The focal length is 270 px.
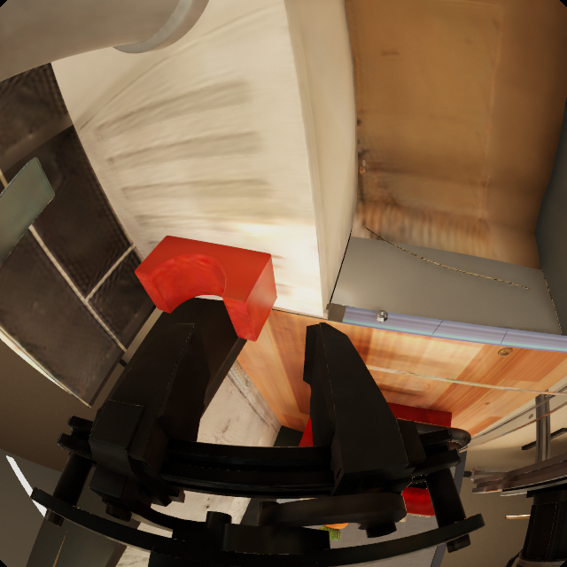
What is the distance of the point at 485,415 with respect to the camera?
166 mm

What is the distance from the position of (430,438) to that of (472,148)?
176 millimetres

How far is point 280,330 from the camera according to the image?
6.54 inches

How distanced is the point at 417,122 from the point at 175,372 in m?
0.19

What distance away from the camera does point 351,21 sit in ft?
0.34

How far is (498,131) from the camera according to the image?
0.12 m

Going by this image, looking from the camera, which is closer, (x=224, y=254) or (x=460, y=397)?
(x=224, y=254)

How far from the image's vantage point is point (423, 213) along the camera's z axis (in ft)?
0.58

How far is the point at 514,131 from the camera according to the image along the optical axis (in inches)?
4.42

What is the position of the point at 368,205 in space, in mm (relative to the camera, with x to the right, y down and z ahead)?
(63, -58, 190)

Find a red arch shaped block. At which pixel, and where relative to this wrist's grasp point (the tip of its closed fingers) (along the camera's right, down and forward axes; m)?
[165, 276], offset (-0.049, -0.025, 0.036)

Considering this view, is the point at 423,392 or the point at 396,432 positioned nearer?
the point at 396,432

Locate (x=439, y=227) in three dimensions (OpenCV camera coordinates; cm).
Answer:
(11.0, -4.0, 16.8)

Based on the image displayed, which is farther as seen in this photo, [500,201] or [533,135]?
[500,201]

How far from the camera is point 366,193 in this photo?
0.621 feet

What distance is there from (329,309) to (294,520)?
0.389 ft

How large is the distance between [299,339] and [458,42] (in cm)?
21.1

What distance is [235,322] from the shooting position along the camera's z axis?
11.4cm
